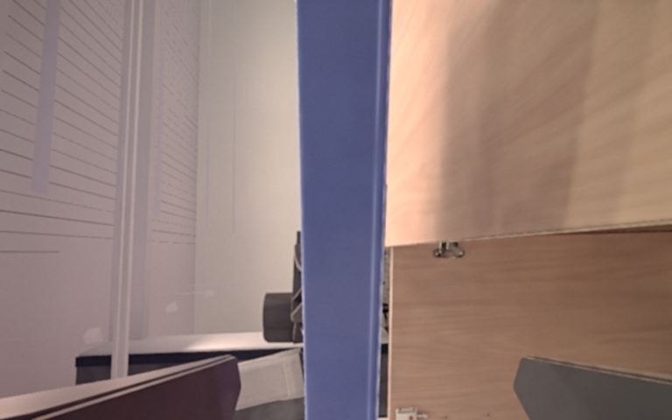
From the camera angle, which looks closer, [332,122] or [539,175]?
[332,122]

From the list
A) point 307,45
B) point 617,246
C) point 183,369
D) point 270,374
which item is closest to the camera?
point 183,369

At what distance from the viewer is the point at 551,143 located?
0.180 metres

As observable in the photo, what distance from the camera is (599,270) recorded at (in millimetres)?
711

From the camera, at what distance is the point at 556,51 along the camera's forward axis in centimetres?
17.5

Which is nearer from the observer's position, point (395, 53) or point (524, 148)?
point (524, 148)

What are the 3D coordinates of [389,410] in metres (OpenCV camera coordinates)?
(0.118, 0.440, 0.752)

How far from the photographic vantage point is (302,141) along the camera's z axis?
0.138 m

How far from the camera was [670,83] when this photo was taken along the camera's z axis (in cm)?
11.8

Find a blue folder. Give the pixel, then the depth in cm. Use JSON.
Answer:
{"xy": [333, 240], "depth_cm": 14.9}

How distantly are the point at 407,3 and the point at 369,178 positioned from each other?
1.360ft

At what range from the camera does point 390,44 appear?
0.131 m

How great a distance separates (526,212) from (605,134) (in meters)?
0.067

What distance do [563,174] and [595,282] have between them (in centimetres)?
71.3

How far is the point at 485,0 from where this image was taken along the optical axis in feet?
0.808

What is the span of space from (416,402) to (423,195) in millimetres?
564

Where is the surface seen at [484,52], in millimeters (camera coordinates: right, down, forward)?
(108, -114, 249)

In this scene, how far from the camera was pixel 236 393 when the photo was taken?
89 millimetres
